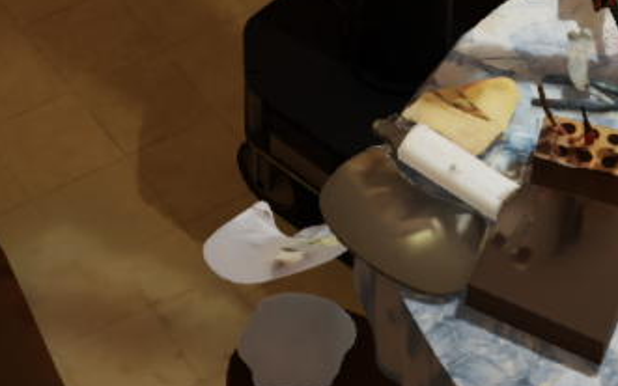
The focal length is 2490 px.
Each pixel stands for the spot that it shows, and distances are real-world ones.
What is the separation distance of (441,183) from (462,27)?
30.67 inches

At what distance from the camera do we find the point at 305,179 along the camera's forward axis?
424.6 cm

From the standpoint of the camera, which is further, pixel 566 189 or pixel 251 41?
pixel 251 41

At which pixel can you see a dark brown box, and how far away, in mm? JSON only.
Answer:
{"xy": [561, 282], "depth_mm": 3418}

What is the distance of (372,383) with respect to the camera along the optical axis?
12.256 ft

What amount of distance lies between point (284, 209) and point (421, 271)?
1053mm

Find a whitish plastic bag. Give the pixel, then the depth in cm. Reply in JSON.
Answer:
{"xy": [305, 355], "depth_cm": 367.1}

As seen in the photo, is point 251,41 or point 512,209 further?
point 251,41

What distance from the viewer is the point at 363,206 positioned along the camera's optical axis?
3535 millimetres

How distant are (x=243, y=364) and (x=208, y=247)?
0.209m

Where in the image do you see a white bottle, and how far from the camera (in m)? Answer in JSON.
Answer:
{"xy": [445, 159], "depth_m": 3.565}

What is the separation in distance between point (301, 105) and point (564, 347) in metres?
0.921

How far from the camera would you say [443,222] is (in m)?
3.518

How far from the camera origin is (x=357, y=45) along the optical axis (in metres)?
4.212

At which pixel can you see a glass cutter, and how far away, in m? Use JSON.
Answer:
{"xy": [581, 62], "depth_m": 3.730}

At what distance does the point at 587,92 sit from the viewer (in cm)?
369.2

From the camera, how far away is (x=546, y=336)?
134.07 inches

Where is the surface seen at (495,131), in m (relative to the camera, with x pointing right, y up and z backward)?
(0.272, 0.090, -3.625)

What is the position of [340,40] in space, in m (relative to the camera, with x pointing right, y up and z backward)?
(0.054, 0.262, -4.270)

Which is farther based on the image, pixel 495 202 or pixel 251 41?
pixel 251 41

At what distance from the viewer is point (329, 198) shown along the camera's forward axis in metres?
3.550
